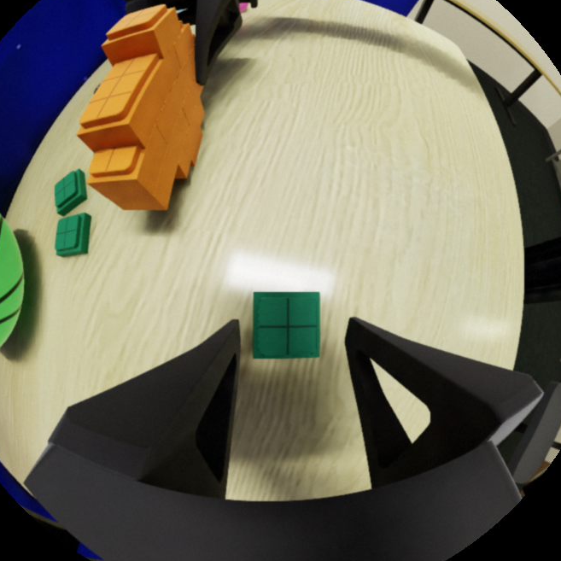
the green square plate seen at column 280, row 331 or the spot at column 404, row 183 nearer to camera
The green square plate seen at column 280, row 331.

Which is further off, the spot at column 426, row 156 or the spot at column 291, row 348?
The spot at column 426, row 156.

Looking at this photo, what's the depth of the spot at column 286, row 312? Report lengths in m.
0.106 m.

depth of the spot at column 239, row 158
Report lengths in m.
0.159 m.

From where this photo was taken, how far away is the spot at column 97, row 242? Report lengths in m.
0.145 m.

